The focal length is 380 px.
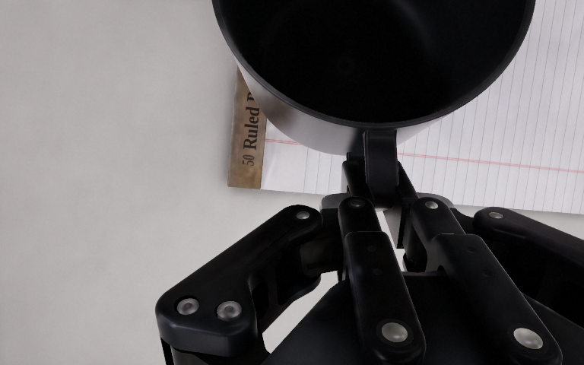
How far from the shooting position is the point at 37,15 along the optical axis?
0.229 meters

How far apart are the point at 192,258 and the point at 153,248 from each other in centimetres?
2.6

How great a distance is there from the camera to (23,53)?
0.754ft

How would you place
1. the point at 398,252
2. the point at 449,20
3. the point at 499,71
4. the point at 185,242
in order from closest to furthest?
the point at 499,71 → the point at 449,20 → the point at 185,242 → the point at 398,252

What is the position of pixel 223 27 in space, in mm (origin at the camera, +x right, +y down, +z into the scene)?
(-26, -59, 147)

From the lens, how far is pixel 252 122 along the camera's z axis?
0.826 ft

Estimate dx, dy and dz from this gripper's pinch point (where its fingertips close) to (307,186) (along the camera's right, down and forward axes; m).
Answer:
(-0.024, 0.004, 0.091)

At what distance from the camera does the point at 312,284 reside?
0.128 metres

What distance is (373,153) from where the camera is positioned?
0.479ft

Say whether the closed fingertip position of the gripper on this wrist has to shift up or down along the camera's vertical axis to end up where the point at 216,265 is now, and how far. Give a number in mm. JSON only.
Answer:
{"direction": "down", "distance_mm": 23}

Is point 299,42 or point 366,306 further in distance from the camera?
point 299,42

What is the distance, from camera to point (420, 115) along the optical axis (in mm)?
220

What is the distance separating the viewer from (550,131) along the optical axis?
29.3 centimetres

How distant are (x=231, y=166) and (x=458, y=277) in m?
0.183

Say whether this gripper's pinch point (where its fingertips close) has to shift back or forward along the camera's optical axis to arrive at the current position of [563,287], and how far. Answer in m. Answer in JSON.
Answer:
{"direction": "back", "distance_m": 0.062}

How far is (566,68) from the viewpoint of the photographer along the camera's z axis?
11.41 inches

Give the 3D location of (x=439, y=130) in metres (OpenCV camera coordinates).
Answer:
(0.106, -0.038, 0.277)

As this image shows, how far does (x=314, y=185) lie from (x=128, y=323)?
0.156m

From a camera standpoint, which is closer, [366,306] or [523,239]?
[366,306]

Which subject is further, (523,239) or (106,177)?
(106,177)

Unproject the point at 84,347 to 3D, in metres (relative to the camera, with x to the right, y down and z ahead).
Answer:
(-0.139, 0.110, 0.256)

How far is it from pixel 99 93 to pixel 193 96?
5.7 cm

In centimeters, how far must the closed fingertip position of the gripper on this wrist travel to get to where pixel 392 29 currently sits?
11.6

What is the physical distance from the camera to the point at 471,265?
0.092 meters

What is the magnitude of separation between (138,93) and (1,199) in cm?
10.5

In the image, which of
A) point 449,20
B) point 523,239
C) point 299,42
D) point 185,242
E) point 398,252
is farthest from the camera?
point 398,252
